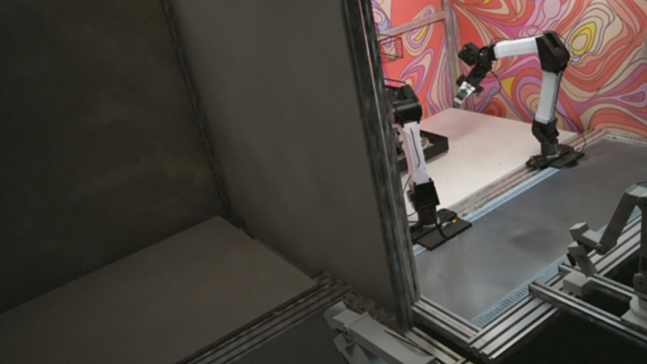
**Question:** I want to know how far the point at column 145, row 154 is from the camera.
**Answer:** Approx. 2.2 meters.

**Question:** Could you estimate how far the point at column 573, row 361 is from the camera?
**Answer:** Approx. 2.4 meters.

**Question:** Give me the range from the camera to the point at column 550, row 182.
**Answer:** Approx. 2.1 meters.

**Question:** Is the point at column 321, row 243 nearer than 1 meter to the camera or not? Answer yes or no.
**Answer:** No.

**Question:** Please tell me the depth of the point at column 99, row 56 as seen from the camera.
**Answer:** Approx. 2.1 meters.

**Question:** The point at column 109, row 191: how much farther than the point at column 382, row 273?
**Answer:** Approx. 0.6 meters.

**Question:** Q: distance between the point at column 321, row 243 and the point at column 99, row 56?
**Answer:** Approx. 0.9 meters.

